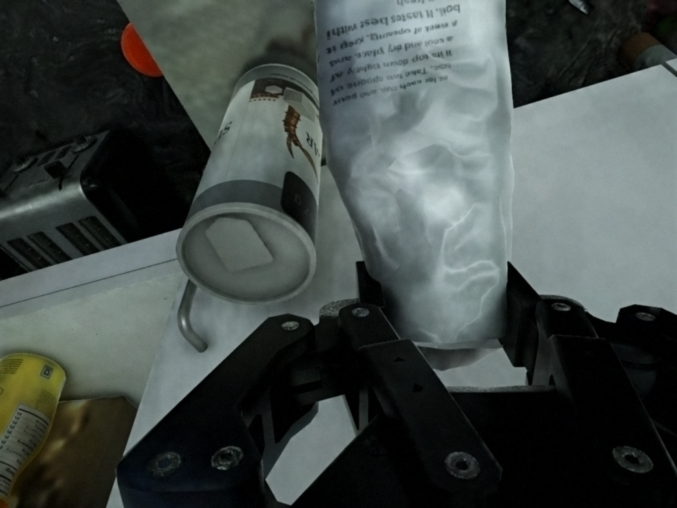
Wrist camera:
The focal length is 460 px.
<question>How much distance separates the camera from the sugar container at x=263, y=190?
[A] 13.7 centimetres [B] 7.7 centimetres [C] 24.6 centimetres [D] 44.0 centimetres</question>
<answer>[C] 24.6 centimetres</answer>
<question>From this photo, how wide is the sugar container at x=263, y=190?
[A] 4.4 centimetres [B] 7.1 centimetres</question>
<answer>[B] 7.1 centimetres</answer>
